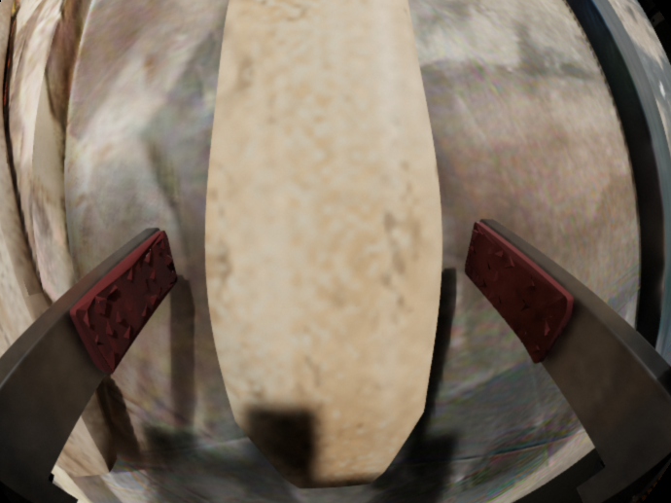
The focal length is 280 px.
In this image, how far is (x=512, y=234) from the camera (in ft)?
0.206

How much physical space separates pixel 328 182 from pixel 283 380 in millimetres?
56

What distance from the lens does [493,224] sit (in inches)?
2.74

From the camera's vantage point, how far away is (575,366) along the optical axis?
3.5cm

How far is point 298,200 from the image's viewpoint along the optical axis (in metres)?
0.069

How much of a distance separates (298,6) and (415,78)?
0.143ft

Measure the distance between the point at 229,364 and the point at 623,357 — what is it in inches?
3.51

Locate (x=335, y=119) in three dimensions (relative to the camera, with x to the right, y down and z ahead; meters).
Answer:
(0.000, -0.034, 0.067)

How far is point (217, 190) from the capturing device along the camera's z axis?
0.067 metres

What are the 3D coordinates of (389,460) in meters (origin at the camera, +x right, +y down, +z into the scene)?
(0.020, 0.077, 0.082)

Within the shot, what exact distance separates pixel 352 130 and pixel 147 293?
67 mm

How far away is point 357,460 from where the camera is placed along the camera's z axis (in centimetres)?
8.1

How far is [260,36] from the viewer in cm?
6.4

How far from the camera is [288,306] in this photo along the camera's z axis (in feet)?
0.234
